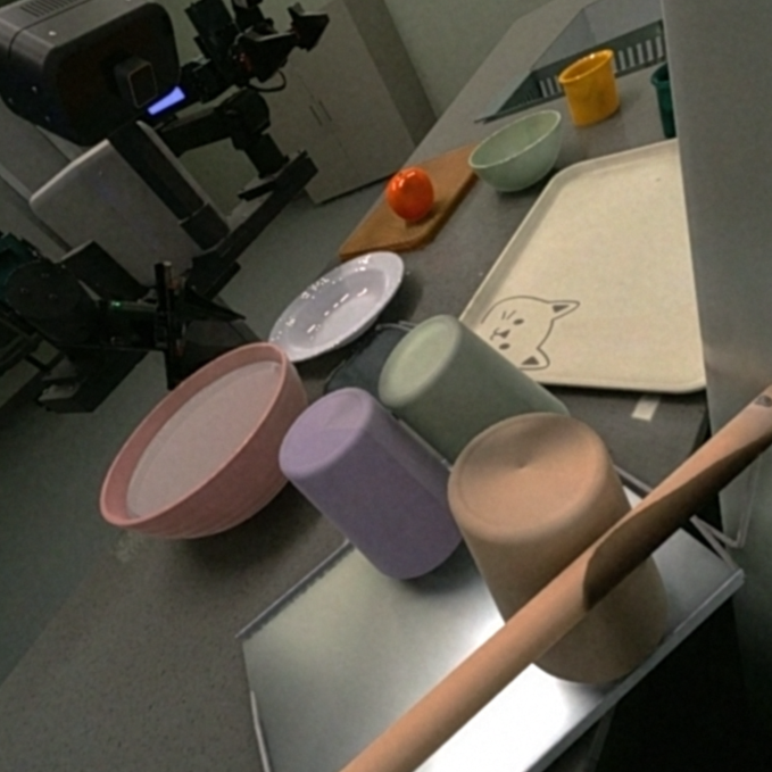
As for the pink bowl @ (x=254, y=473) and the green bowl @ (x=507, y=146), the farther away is the green bowl.
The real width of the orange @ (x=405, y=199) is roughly 2.8 inches.
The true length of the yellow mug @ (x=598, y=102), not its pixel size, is 4.0 inches.
